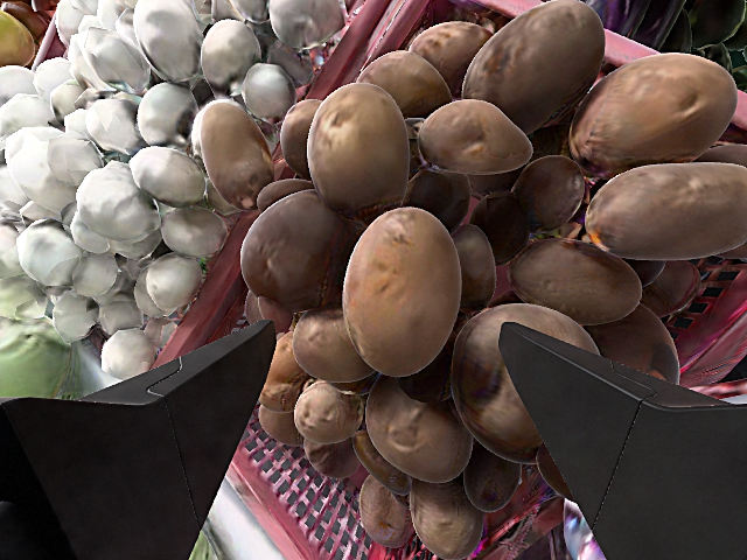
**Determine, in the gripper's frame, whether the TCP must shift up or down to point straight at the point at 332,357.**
Move the gripper down.

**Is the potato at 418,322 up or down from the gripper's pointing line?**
It's down in the gripper's frame.

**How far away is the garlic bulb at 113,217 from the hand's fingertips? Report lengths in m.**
Something like 0.237 m.

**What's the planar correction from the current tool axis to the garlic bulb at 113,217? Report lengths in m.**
It's 0.194 m left and 0.022 m up.

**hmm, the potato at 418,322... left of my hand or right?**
I'd say right.

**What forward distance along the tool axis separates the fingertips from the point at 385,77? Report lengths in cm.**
Roughly 13.1 cm ahead of the tips.

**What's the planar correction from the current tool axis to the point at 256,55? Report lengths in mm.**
Go 94 mm left and 138 mm up.

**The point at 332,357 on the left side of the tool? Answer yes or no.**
yes

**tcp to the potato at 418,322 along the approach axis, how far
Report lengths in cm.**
3.3 cm in the pointing direction.

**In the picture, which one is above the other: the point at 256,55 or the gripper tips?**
The point at 256,55 appears above the gripper tips in the picture.

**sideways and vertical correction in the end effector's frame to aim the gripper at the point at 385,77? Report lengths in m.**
It's 0.004 m right and 0.110 m up in the gripper's frame.

